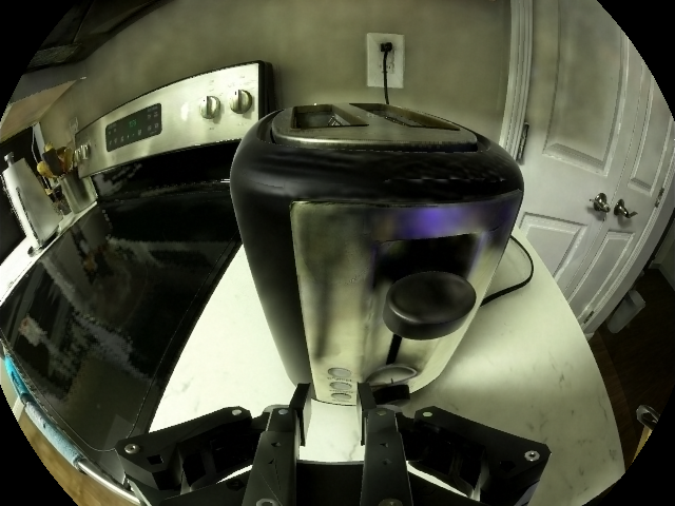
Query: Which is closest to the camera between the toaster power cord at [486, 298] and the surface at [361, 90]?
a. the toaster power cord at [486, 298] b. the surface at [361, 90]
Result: a
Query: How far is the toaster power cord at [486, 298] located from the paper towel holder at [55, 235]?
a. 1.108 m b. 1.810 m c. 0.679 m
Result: a
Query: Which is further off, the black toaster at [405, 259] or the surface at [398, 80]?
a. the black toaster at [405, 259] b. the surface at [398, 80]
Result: b
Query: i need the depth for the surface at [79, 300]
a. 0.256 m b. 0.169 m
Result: a
